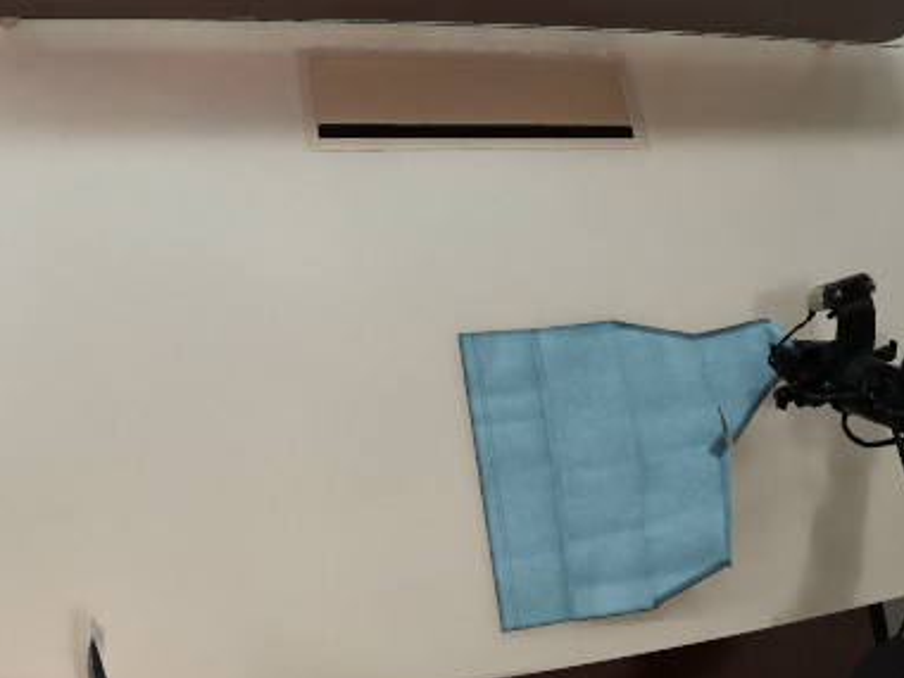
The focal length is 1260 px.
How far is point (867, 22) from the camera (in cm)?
148.1
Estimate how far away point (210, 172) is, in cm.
125.0
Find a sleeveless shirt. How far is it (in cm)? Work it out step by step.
Location: (593, 474)
Endpoints: (618, 321), (659, 604)
Size in the image = sqrt((659 - 618)^2 + (604 - 321)^2) = 286 px
True size ≈ 29.5 cm
Depth = focal length * true size / size in the image = 1260 * 29.5 / 286 = 130.0 cm
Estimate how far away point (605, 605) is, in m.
1.19
